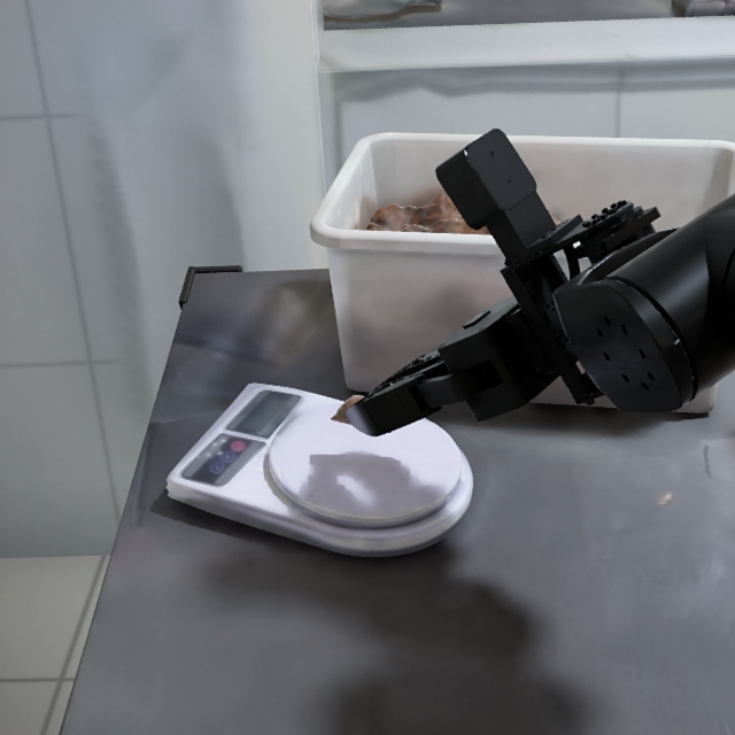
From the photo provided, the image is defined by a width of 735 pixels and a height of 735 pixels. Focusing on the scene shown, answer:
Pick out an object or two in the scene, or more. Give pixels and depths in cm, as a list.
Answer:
- kitchen scale [330, 507]: 95.7 cm

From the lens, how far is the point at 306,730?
81.8cm

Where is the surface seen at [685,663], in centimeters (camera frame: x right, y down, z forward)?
(19.9, 18.5, 85.0)

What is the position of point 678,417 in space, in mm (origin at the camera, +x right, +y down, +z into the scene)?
(251, 40, 1094)

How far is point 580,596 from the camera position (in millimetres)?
911

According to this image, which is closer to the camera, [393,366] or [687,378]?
[687,378]

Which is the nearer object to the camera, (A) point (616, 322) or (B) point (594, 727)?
(A) point (616, 322)

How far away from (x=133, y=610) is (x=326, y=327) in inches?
16.11

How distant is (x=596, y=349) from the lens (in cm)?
71.5

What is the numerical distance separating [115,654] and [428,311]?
373 mm

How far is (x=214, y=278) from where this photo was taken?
1.361 meters

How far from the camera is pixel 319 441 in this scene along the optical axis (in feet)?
3.355

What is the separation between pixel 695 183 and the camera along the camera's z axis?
1186 millimetres

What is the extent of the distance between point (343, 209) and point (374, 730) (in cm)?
47.2

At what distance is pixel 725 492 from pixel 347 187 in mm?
397

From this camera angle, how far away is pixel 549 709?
822 millimetres

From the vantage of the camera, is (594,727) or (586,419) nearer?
(594,727)

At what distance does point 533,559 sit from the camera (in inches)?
37.28
